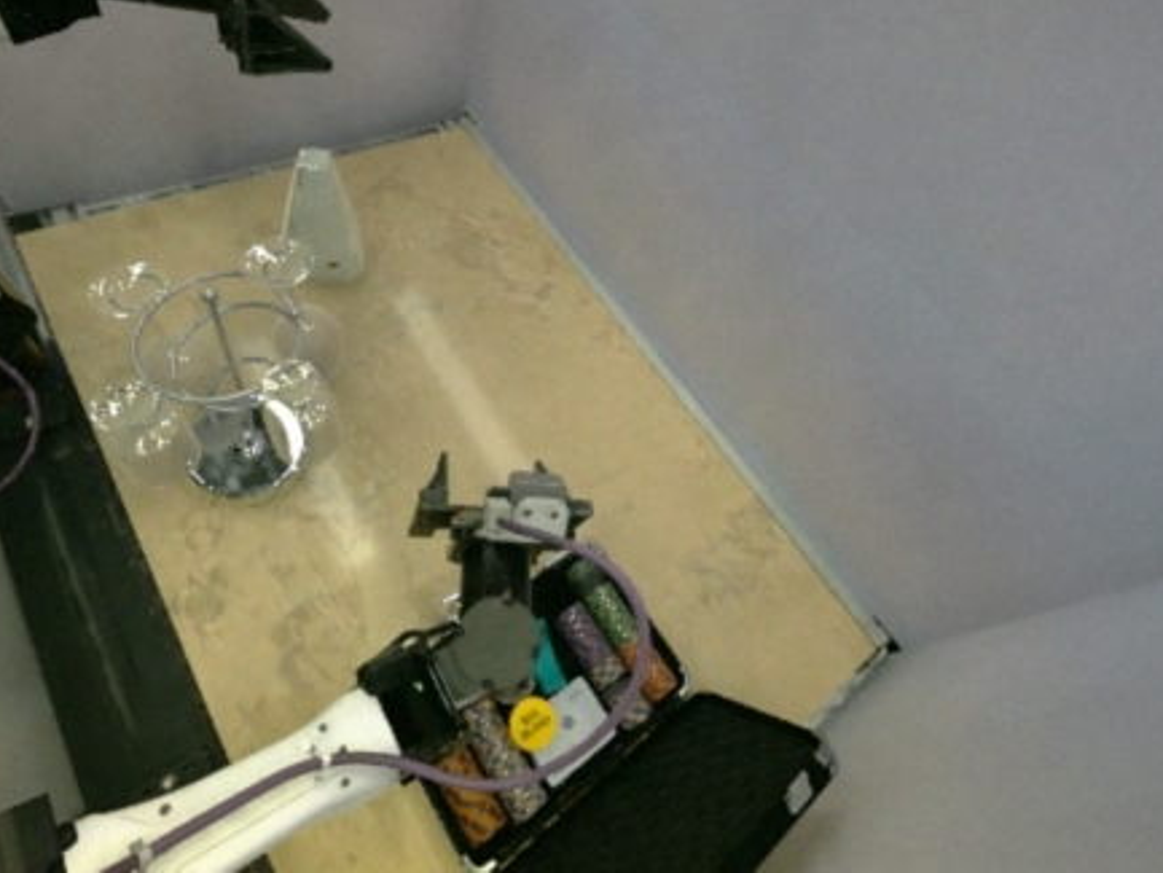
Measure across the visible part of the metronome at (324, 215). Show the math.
Real size ≈ 7.6 cm
Endpoints: (301, 218), (354, 212)
Size in the image = sqrt((354 - 301)^2 + (218 - 212)^2) = 53 px
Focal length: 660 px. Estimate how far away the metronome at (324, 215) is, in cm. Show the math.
Depth = focal length * real size / size in the image = 660 * 7.6 / 53 = 94.6 cm
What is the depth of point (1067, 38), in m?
0.510
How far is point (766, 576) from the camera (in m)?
0.907
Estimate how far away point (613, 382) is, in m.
1.019
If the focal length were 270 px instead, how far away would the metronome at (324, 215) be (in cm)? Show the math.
Depth = focal length * real size / size in the image = 270 * 7.6 / 53 = 38.7 cm
